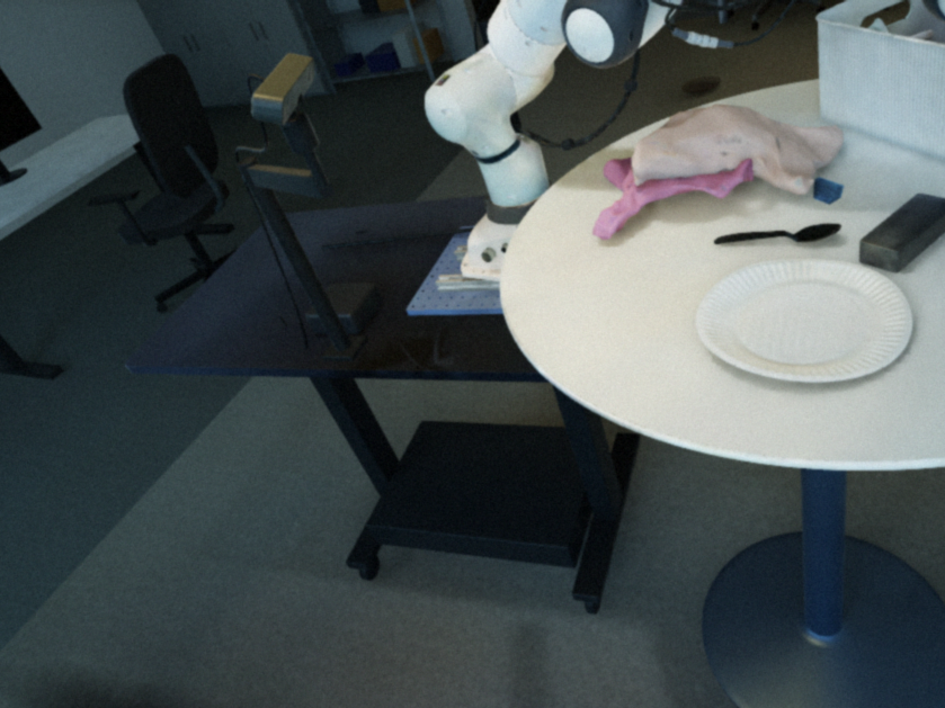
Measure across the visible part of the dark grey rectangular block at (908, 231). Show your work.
True size ≈ 5.9 cm
Endpoints: (893, 213), (924, 250)
Size in pixels = √((924 - 893)² + (250 - 213)²) = 48 px
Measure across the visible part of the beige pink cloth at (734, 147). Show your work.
True size ≈ 28.9 cm
Endpoints: (638, 142), (836, 153)
Size in pixels = √((836 - 638)² + (153 - 142)²) = 198 px
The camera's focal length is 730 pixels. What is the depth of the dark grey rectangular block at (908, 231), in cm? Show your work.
Distance = focal length × true size / size in pixels = 730 × 5.9 / 48 = 89.7 cm
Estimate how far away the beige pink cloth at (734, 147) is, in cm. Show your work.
Distance = focal length × true size / size in pixels = 730 × 28.9 / 198 = 106.6 cm
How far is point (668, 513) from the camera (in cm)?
200.8
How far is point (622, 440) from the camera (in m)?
2.111
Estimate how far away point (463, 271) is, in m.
1.405
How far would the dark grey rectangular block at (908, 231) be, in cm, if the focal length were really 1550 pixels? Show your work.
Distance = focal length × true size / size in pixels = 1550 × 5.9 / 48 = 190.5 cm
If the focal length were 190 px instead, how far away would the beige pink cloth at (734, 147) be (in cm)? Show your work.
Distance = focal length × true size / size in pixels = 190 × 28.9 / 198 = 27.7 cm
